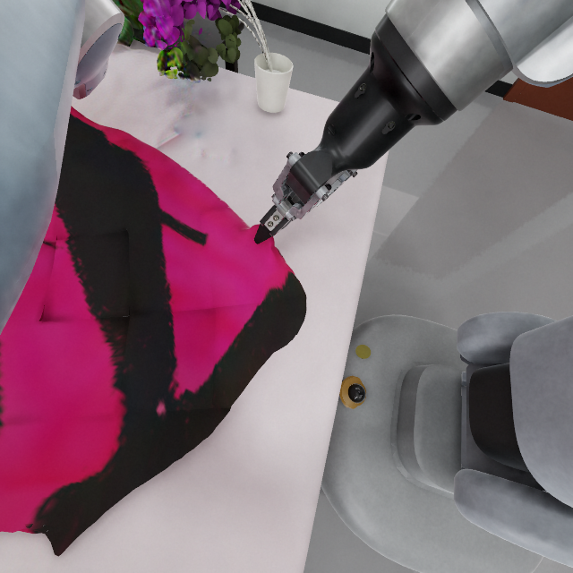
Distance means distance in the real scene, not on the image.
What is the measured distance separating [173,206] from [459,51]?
1.056 feet

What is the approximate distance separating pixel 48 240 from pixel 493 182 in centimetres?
185.7

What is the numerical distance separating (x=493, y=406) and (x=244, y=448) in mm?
317

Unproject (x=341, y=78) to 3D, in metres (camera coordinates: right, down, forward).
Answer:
(0.347, -1.313, 1.655)

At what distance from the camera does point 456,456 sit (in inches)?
20.39

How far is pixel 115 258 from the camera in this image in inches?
14.86

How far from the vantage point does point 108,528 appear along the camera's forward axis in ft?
0.946

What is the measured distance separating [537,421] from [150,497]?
1.356ft

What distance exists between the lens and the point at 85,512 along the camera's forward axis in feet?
0.927

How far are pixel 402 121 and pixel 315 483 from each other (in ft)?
1.282

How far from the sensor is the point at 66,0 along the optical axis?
0.066m

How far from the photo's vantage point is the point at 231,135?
0.581m

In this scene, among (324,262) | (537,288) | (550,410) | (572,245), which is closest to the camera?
(550,410)

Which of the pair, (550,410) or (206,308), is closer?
(550,410)

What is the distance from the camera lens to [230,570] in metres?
0.286

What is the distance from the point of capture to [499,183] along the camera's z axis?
1412 mm

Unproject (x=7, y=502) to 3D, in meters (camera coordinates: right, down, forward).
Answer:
(-0.296, 0.229, 0.278)

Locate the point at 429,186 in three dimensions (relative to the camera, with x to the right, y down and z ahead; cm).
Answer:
(72.6, -50.8, 133.4)

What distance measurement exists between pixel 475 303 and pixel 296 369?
1028 mm

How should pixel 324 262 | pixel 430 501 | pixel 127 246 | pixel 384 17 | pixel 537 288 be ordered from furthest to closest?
pixel 537 288 → pixel 430 501 → pixel 324 262 → pixel 127 246 → pixel 384 17

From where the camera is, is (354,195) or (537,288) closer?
(354,195)

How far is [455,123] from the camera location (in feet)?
5.261
